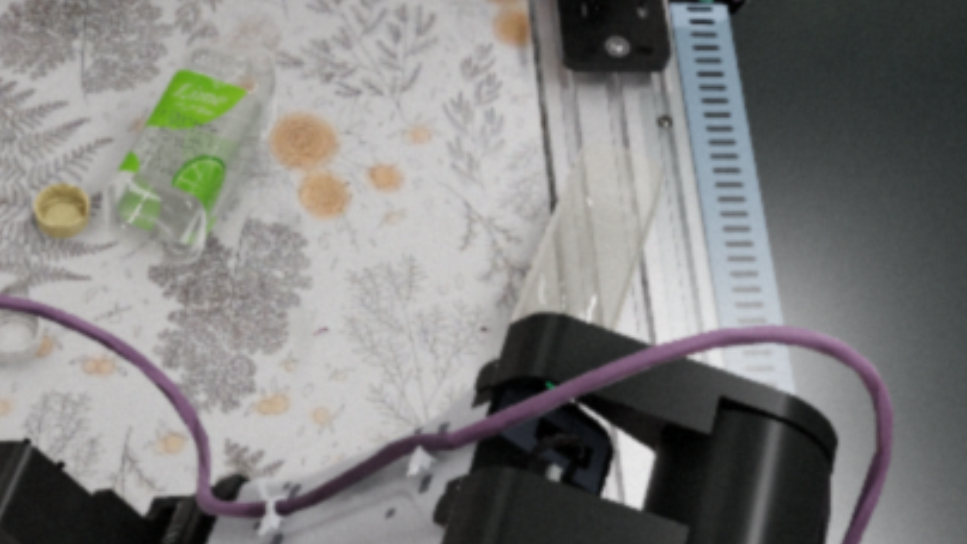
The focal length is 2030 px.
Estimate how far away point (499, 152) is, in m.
1.256
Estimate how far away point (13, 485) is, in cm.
78.8
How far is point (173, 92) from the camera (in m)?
1.168
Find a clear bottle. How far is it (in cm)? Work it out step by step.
Position in the image: (230, 94)
Opposite edges: (134, 251), (267, 16)
Size in the image = sqrt((267 - 134)**2 + (251 - 16)**2) = 270 px
True size ~ 16.6 cm
Depth = focal length * true size / size in the image = 2030 * 16.6 / 270 = 124.8 cm
